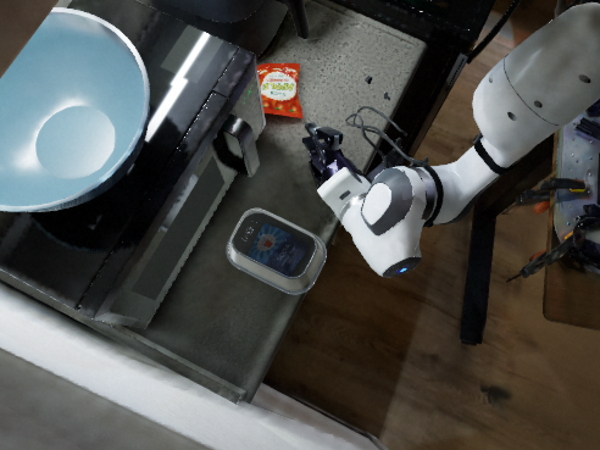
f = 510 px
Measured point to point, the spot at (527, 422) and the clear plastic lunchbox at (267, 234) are 1.349 m apart.
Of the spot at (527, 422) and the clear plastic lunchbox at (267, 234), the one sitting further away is the spot at (527, 422).
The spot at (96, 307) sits 0.726 m from the camera.
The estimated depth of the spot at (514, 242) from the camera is 1.921 m.
